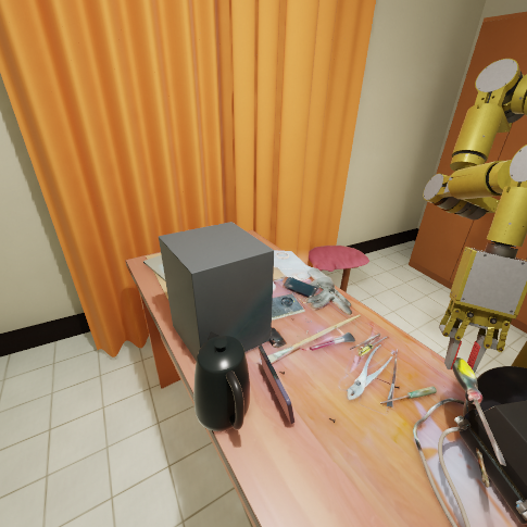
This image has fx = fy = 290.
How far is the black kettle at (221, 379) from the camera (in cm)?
56.2
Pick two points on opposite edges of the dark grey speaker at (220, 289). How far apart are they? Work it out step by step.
Physical size ≈ 27.5 cm
Endpoints: (168, 299), (272, 281)
Apparent size = √((272 - 168)² + (299 - 281)²) = 106 px
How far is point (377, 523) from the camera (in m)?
0.469
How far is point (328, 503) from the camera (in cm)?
48.7
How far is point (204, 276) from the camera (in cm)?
58.0
